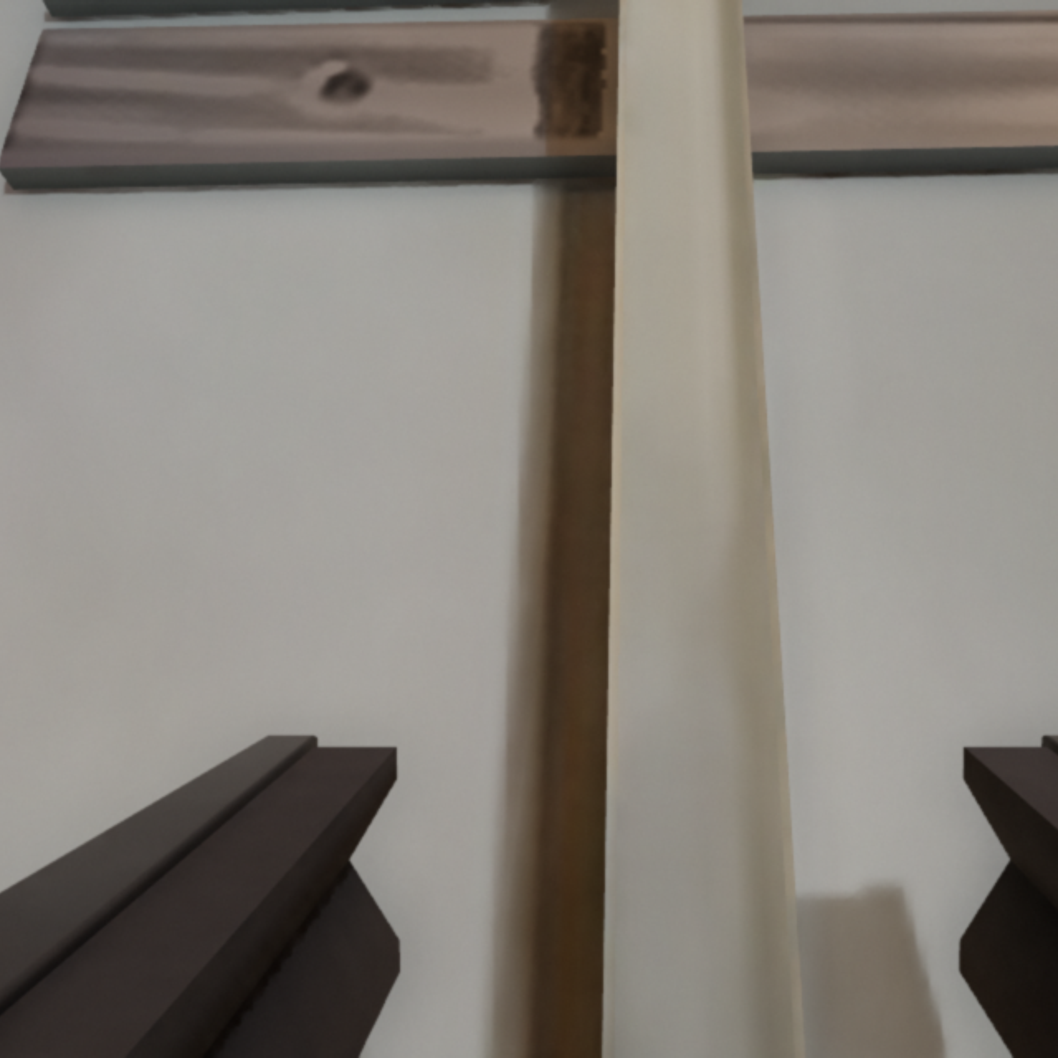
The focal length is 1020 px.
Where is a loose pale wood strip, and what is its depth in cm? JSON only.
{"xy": [676, 134], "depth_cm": 11.3}
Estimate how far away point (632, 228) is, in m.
0.106
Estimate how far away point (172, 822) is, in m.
0.070
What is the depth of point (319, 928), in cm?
8.2
